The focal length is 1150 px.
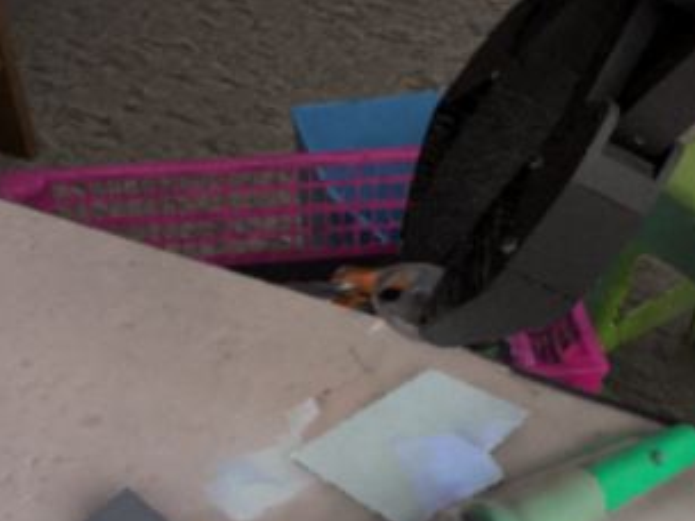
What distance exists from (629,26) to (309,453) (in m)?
0.190

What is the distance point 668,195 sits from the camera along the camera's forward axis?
3.797ft

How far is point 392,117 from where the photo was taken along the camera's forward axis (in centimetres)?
132.3

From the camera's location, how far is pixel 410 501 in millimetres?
386

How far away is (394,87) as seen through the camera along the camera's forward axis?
7.155 feet

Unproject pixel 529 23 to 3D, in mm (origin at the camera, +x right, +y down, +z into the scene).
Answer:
(54, -71, 342)

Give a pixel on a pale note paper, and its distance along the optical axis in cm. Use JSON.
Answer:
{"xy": [408, 478], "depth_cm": 39.4}

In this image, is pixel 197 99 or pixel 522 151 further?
pixel 197 99

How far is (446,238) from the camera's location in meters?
0.377

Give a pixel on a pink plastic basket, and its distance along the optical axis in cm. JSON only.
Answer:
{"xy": [33, 183], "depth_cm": 89.5}

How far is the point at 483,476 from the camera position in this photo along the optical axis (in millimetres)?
394

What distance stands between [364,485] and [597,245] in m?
0.135

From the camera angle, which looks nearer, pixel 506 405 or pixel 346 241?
pixel 506 405

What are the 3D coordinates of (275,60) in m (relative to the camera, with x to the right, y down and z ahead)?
(-0.139, -0.390, 2.272)

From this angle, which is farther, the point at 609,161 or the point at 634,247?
the point at 634,247

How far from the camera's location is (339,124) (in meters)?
1.317

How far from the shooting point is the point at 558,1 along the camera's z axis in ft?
1.086

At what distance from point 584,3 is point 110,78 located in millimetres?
1989

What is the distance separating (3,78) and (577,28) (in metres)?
1.718
